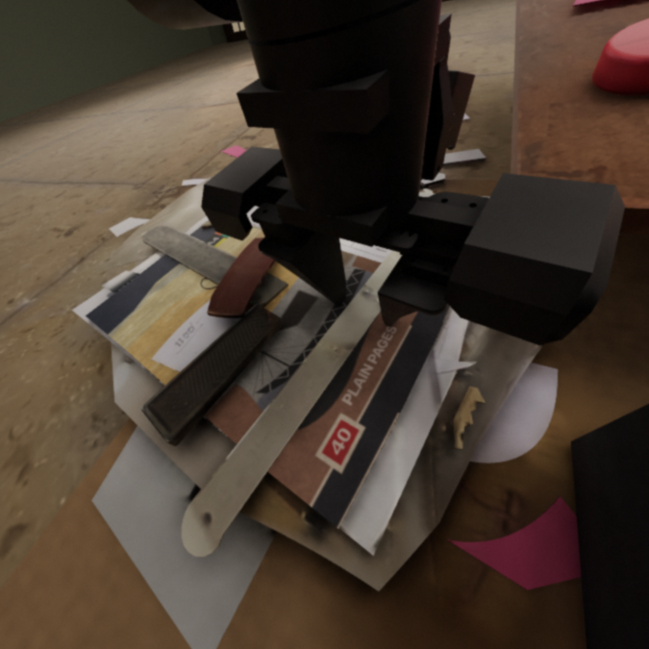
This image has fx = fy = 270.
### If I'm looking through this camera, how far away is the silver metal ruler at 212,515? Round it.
14 cm

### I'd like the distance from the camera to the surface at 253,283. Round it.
22 cm

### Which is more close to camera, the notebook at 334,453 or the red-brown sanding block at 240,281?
The notebook

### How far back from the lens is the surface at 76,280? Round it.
38 cm

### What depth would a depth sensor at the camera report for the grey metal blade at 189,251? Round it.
28 cm

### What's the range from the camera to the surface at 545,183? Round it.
10 cm

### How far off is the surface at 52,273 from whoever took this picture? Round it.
40 cm

